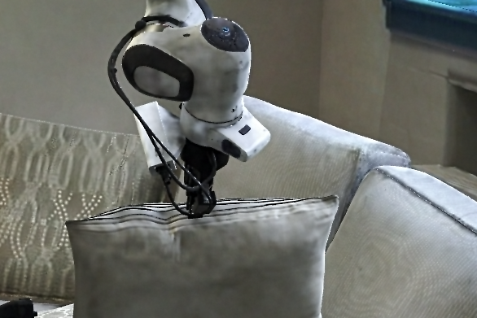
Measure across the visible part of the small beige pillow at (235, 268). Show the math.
Actual size ~ 38.5 cm
Opposite edges: (75, 278), (324, 263)
Apparent size = sqrt((324 - 75)**2 + (278 - 263)**2) = 249 px
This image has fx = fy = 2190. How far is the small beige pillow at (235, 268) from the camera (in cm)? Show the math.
Distance = focal length * actual size / apparent size = 2190 * 38.5 / 249 = 338.6 cm
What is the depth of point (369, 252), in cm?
368.6
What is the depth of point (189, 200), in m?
3.27
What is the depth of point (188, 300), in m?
3.35
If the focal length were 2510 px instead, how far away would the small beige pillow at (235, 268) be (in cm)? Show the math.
Distance = focal length * actual size / apparent size = 2510 * 38.5 / 249 = 388.1 cm
